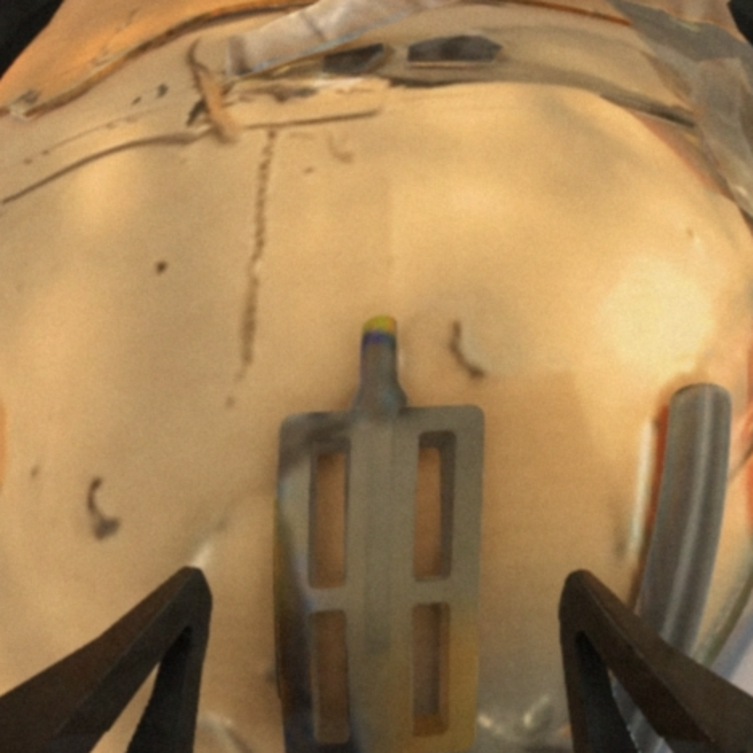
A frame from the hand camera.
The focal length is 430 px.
Operator: Gripper-to-pedal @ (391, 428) alignment offset, please. Report lengths in cm. Reply in plain English.
Robot: Aiming the tool tip at the pedal without moving forward requires 0.2 cm right and 2.2 cm up.
Operator: Distance from the jaw tips to the dark grey metal tube @ (686, 568) along the approach axis? Report lengths in cm. Reply in plain English.
Robot: The along-axis distance from the fingertips to the dark grey metal tube @ (686, 568) works out to 1.1 cm.
Operator: Are the gripper fingertips closer than 20 cm to point (267, 395)? True or false?
Robot: True
Operator: What's the lateral misalignment of point (481, 269) relative to the jaws? Report lengths in cm. Reply in plain English.
Robot: The side-to-side move that centers the gripper on point (481, 269) is 3.8 cm right.
Operator: How far past the fingertips, in the pointing direction, is the pedal? Report lengths in cm. Reply in plain English.
Robot: In the gripper's forward direction, the gap from the tips to the pedal measures 4.1 cm.
Operator: what's the forward distance to point (615, 171) from the fingertips along the tool axis
Report lengths in cm. Reply in plain English.
Robot: The gripper's remaining advance to be level with point (615, 171) is 16.3 cm.
